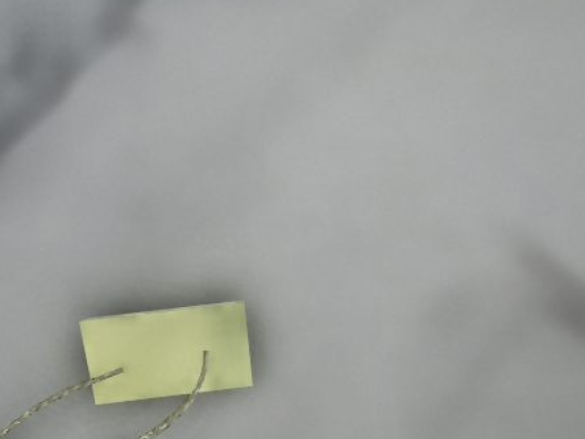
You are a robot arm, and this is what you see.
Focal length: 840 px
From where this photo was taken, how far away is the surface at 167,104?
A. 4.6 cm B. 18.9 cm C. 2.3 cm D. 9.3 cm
B
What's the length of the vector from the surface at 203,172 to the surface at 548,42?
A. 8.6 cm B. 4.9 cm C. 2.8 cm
A
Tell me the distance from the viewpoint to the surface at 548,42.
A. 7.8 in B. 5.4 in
A
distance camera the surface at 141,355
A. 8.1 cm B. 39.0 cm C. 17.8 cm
C
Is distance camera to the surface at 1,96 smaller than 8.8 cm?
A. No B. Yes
A
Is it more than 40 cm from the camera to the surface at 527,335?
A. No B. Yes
A
